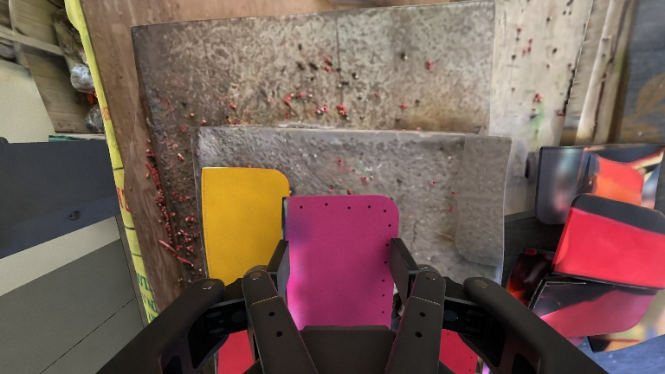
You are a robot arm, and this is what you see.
What is the depth value of the red black leather panel near <590, 252> in inches?
Answer: About 7.8 inches.
how far is it the red black leather panel near <590, 252> to point <500, 114>
(in inches)
Answer: About 5.4 inches.
So how far away from us is point <133, 241> in this picture in inches?
Answer: About 10.4 inches.
distance from camera to point <517, 201> in inches?
Answer: About 10.0 inches.
Tell me if point <500, 114> is nearer to the camera than 20 inches. (yes/no)
Answer: Yes.
Point <345, 19> and point <112, 277>: how much farther off is the second one in inches?
Answer: About 34.2 inches.
Let me know the depth of point <433, 124>. (in inches)
Answer: About 8.2 inches.
